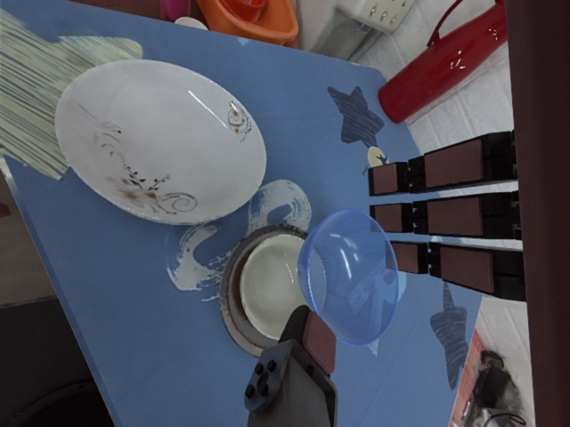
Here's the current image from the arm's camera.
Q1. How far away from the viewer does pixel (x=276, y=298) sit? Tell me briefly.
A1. 22.6 centimeters or so.

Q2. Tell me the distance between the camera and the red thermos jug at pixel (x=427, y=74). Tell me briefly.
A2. Close to 43.5 centimeters.

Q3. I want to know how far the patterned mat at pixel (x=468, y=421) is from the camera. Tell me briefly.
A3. I'd say 51.6 centimeters.

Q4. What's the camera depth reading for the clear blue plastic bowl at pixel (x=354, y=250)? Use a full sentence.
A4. The clear blue plastic bowl at pixel (x=354, y=250) sits about 17.9 centimeters away.

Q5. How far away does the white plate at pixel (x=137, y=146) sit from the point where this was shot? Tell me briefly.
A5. About 17.7 centimeters from the camera.

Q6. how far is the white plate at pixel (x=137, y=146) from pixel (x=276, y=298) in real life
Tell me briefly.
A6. Around 22.6 centimeters, point to point.

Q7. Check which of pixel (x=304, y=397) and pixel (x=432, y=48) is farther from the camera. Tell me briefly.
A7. Pixel (x=432, y=48), by depth.

